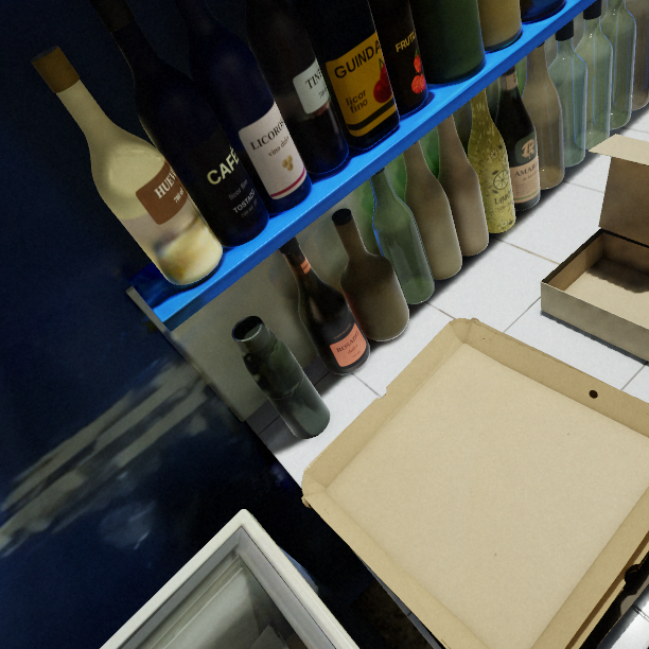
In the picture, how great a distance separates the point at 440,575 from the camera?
2.007 ft

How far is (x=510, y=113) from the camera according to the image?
0.93m

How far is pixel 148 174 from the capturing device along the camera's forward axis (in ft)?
1.84

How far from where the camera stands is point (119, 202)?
1.855ft

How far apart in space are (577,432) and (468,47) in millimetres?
540

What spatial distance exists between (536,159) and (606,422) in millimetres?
555

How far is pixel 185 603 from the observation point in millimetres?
857

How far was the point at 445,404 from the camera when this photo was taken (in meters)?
0.76

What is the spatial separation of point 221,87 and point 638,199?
25.07 inches

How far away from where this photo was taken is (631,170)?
781 millimetres

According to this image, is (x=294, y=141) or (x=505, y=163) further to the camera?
(x=505, y=163)

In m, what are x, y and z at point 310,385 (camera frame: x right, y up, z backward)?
(-0.023, -0.098, -0.844)

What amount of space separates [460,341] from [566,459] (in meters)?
0.24

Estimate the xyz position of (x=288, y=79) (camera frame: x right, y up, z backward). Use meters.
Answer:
(-0.042, 0.292, -0.620)

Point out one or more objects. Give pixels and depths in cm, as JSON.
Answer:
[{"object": "white chest freezer", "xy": [330, 615], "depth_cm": 78.7}, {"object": "shallow cardboard box", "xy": [419, 509], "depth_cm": 67.1}, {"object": "coffee liqueur bottle", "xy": [208, 174], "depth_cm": 60.0}, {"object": "dark blue liqueur bottle", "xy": [228, 99], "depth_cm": 58.0}, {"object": "dark green thermos", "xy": [295, 410], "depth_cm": 83.4}]

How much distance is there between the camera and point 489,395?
74.1 centimetres

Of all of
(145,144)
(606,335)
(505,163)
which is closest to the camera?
(145,144)

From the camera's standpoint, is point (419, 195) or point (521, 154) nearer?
point (419, 195)
